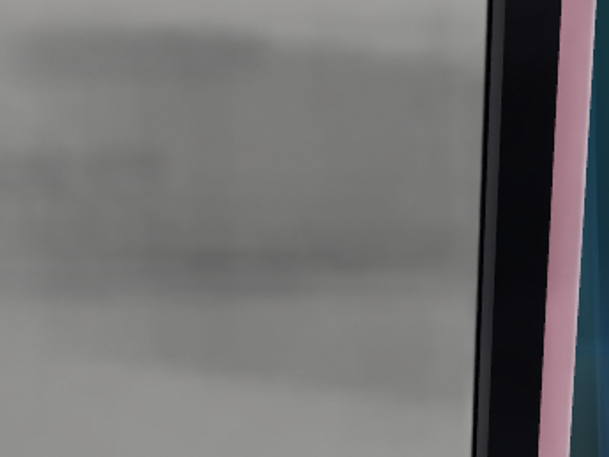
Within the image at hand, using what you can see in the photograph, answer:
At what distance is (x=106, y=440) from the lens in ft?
0.31

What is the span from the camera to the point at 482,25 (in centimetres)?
8.5

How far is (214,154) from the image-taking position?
88 mm

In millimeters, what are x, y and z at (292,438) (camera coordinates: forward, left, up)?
(95, 1, -11)

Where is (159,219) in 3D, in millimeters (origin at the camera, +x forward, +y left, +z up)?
(90, 7, 0)

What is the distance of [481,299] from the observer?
0.10 meters

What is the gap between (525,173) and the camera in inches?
3.50

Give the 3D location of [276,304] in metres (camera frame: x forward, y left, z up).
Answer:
(0.092, 0.001, -0.004)

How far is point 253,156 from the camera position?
88mm

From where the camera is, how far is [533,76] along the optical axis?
87 mm

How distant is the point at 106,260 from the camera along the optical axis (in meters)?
0.09

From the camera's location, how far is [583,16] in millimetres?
86
